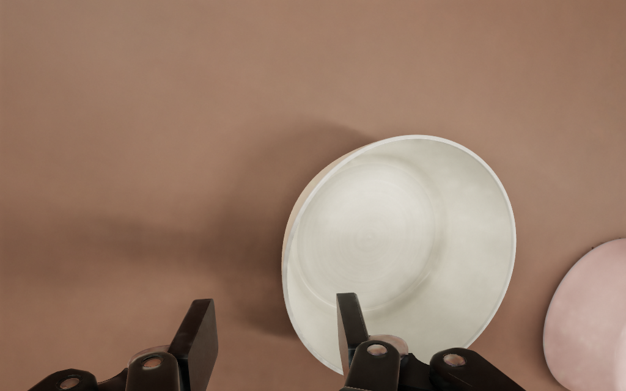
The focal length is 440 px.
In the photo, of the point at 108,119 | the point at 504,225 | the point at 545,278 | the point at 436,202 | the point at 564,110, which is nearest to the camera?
the point at 108,119

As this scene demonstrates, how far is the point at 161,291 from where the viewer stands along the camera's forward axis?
0.724ft

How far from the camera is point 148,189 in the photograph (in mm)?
210

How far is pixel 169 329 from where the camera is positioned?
0.226 m

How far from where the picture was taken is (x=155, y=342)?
0.225 meters

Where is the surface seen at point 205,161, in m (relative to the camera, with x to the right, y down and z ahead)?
(-0.052, -0.017, 0.215)

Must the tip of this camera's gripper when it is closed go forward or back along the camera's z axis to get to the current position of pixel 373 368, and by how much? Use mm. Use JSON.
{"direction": "back", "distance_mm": 55}

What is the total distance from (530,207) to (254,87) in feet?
0.617

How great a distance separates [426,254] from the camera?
25.8cm

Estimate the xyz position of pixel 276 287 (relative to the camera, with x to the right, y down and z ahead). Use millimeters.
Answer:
(-20, 50, 238)

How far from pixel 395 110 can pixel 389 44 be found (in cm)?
3.4

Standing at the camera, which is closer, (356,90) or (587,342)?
(356,90)

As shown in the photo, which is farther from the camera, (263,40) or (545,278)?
(545,278)

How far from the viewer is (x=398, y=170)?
24.2cm

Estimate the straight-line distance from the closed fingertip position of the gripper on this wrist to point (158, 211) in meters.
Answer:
0.090

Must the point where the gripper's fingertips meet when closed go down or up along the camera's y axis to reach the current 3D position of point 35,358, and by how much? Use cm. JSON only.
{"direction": "down", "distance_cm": 3.1}

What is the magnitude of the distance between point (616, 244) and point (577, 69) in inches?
4.79

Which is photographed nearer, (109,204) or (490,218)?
(109,204)

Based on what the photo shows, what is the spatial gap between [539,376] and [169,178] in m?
0.282

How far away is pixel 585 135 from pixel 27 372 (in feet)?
1.116

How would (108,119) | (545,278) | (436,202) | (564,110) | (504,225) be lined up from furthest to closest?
(545,278) → (564,110) → (436,202) → (504,225) → (108,119)

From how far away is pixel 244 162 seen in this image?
0.724 feet

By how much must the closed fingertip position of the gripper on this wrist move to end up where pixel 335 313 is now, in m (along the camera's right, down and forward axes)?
(0.025, 0.019, 0.083)

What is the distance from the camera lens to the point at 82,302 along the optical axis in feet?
0.692

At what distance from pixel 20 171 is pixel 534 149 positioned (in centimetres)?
27.6

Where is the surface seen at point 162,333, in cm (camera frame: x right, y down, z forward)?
(-7.7, 7.1, 22.5)

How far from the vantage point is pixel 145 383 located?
0.105 m
